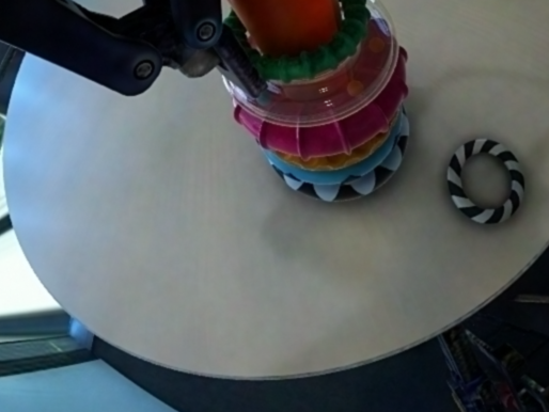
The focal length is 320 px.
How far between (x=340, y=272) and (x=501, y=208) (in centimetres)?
12.2

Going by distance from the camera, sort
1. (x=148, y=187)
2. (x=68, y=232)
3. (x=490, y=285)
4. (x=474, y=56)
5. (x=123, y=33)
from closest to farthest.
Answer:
(x=123, y=33), (x=490, y=285), (x=474, y=56), (x=148, y=187), (x=68, y=232)

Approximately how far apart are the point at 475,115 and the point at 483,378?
0.20 m

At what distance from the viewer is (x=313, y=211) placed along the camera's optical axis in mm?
230

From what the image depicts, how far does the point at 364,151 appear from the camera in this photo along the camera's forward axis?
16.0cm

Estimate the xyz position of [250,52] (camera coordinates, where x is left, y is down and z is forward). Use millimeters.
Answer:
(9, -59, 115)

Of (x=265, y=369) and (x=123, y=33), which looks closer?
(x=123, y=33)

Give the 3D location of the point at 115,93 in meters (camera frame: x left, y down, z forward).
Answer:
(0.182, -0.130, 0.325)

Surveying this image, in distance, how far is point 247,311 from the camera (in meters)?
0.23

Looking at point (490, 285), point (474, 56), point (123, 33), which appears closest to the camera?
point (123, 33)

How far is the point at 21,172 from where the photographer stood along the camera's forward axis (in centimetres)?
36.7

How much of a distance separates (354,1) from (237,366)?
0.24 meters

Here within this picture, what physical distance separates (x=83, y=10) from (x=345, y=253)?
202mm

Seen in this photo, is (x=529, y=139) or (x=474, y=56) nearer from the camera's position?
(x=529, y=139)

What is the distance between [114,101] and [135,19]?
29.9cm

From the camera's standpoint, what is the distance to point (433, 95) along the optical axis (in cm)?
21.8

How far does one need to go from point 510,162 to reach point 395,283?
0.12m

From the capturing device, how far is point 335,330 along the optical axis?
209mm

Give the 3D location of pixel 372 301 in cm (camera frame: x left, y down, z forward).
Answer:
(-6.6, 6.5, 20.6)

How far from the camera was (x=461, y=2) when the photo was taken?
0.22m

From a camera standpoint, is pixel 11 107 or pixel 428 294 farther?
pixel 11 107

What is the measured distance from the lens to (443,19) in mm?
225

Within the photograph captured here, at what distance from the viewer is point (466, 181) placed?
20.0 cm
